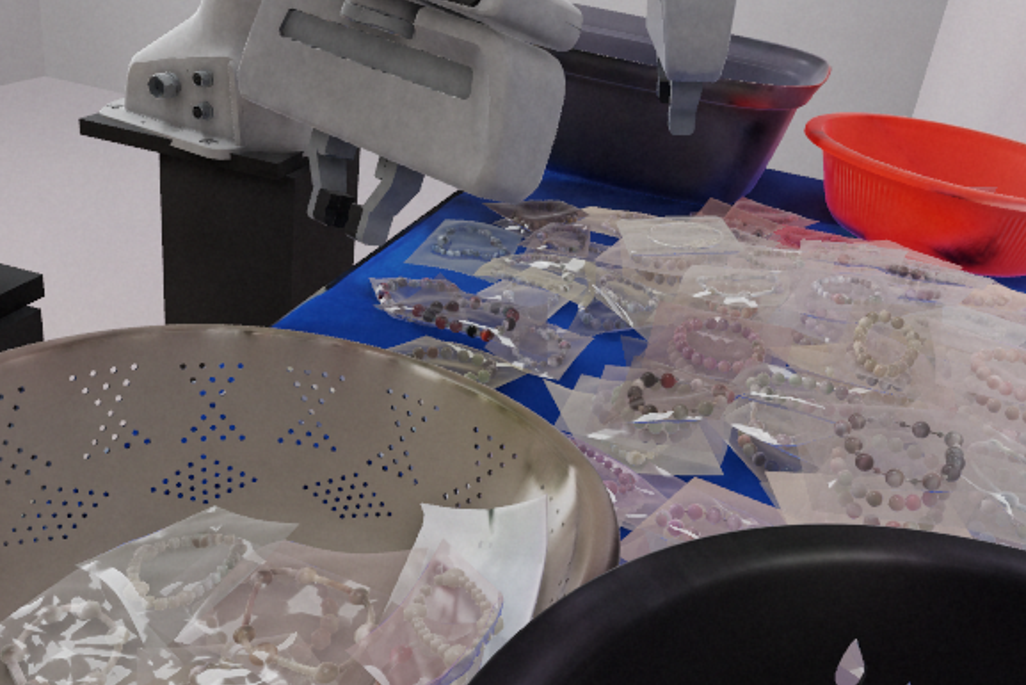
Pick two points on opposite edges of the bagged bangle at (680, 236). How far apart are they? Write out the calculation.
Real span ~ 8.7 cm
Edge pixels: (621, 236), (734, 236)
Span in the image = 734 - 621 = 113 px
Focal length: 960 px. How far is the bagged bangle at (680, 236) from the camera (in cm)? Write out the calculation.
Distance from the camera = focal length * real span / span in the image = 960 * 8.7 / 113 = 73.9 cm
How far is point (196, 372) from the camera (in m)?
0.43
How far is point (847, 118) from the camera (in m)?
1.05
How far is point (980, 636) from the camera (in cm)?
32.7
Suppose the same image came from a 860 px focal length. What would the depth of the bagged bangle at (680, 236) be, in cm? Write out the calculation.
Distance from the camera = focal length * real span / span in the image = 860 * 8.7 / 113 = 66.2 cm
